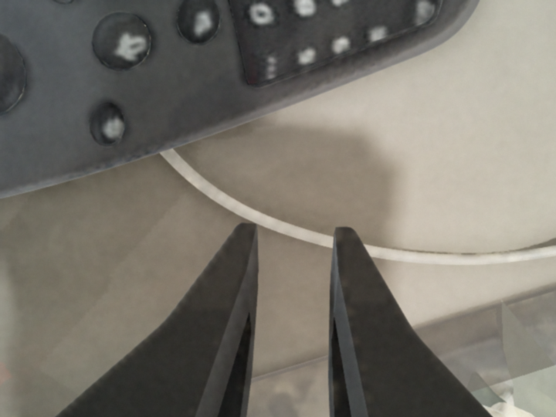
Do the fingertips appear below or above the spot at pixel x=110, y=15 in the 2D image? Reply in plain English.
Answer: The fingertips appear below the spot at pixel x=110, y=15 in the 2D image.
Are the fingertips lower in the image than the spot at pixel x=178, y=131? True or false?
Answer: True.
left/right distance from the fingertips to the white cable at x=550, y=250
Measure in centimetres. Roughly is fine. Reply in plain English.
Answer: Measured left/right from the fingertips, the white cable at x=550, y=250 sits 8 centimetres to the right.
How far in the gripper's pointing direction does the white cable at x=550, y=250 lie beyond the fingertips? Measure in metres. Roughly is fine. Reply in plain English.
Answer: Counting only the direction the gripper points, the white cable at x=550, y=250 is ahead of the jaw tips by 0.07 metres.
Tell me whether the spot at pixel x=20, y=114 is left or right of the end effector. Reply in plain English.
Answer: To line up with the spot at pixel x=20, y=114, the gripper must shift left.
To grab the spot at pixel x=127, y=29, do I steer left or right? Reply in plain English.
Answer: To center on the spot at pixel x=127, y=29, the arm must translate left.
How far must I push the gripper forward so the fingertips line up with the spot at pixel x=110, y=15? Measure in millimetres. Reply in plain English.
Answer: The gripper's remaining advance to be level with the spot at pixel x=110, y=15 is 35 millimetres.
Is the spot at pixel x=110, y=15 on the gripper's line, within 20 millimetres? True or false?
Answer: False.
